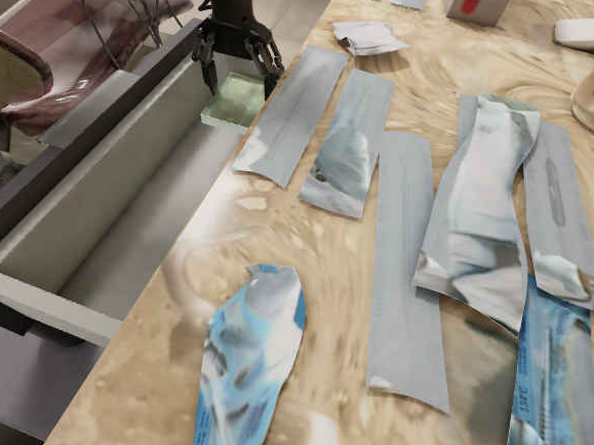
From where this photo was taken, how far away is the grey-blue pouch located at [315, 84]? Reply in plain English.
The range from the camera to the grey-blue pouch located at [315, 84] is 37.2 centimetres.
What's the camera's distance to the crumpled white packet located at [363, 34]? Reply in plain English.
From the lens, the crumpled white packet located at [363, 34] is about 43.3 centimetres away.
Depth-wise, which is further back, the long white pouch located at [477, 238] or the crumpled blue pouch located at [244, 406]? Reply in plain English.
Between the long white pouch located at [477, 238] and the crumpled blue pouch located at [244, 406], the one lying at greater depth is the long white pouch.
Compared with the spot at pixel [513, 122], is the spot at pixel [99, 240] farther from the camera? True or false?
true
